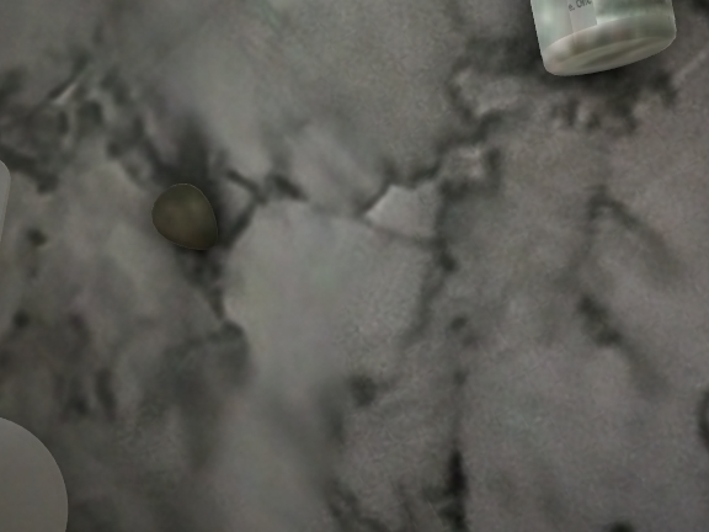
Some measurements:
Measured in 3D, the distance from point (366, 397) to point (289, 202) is 5 centimeters.
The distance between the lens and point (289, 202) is 18 centimeters.
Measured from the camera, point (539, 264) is 17 centimeters away.
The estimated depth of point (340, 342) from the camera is 17 centimeters.
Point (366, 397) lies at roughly 17 centimeters from the camera.
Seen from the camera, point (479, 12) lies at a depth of 18 centimeters.
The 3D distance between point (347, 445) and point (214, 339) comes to 4 centimeters.
